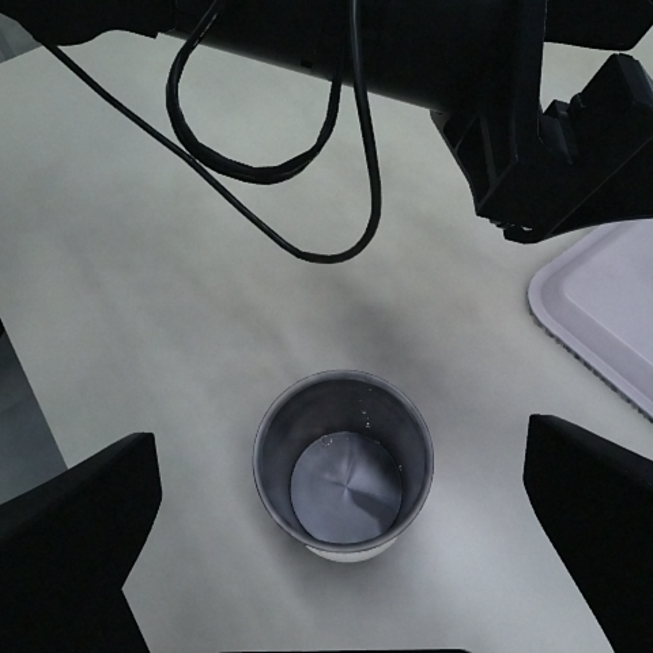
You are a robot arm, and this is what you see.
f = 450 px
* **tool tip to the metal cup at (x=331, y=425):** 12.2 centimetres.
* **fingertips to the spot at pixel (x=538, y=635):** 16.6 centimetres.
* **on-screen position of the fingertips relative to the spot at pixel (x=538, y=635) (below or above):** Above.
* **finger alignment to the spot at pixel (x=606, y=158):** 7.0 centimetres right / 7.6 centimetres up.
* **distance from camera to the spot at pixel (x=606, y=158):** 11.8 centimetres.
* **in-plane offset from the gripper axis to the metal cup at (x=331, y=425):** 0.1 centimetres left / 5.3 centimetres down.
